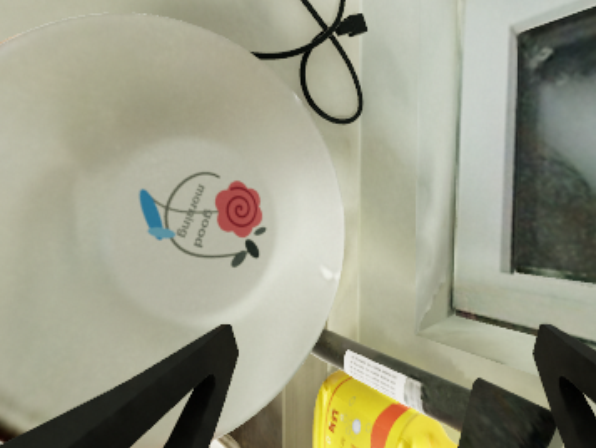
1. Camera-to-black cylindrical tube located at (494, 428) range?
187 mm
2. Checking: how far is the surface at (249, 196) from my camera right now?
211 mm
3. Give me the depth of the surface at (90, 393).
137 mm
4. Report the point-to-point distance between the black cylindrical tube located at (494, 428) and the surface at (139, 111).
279 mm
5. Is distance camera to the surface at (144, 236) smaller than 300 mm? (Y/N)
Y
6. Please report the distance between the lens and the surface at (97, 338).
147 mm
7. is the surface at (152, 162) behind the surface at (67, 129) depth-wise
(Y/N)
Y
